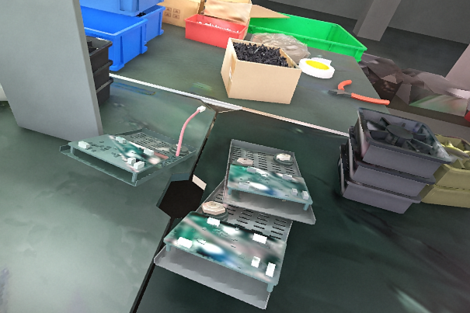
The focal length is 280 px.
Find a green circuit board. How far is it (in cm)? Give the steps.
Position in the image: (289, 188)
Edge pixels: (226, 171), (307, 189)
Span in the image = sqrt((307 - 226)^2 + (189 - 171)^2) = 83 px
Actual span ≈ 11.2 cm
Distance from the camera = focal length * actual span / span in the image = 280 * 11.2 / 83 = 37.8 cm
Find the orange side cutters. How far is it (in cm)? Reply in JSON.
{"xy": [372, 101], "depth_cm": 78.1}
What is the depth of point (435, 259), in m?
0.374
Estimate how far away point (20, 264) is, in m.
0.282
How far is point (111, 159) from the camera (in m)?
0.315
